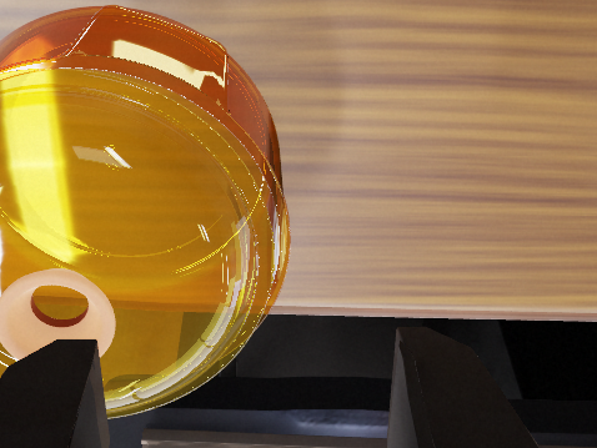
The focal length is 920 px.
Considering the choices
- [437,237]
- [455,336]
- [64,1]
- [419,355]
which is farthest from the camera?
[455,336]

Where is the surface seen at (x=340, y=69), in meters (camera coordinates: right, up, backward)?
(0.010, 0.037, -0.217)

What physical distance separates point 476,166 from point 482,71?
0.085ft

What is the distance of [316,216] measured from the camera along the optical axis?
0.239m

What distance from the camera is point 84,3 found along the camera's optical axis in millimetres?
207

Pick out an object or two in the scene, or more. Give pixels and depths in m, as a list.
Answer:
- clear yellow pot lid (115, 171): 0.173 m

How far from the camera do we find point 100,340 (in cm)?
17.8

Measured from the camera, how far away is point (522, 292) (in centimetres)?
25.4

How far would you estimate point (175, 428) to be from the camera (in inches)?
13.25

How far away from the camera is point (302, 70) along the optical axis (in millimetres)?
217

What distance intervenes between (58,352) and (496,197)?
134 millimetres

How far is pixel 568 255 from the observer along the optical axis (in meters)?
0.248

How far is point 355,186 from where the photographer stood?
235 millimetres

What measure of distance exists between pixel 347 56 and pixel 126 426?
182mm

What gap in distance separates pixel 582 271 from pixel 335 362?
0.763 meters

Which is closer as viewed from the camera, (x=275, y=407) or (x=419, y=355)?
(x=419, y=355)

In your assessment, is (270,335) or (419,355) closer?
(419,355)

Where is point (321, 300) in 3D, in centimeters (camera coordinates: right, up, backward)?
(0.6, -2.1, -25.5)
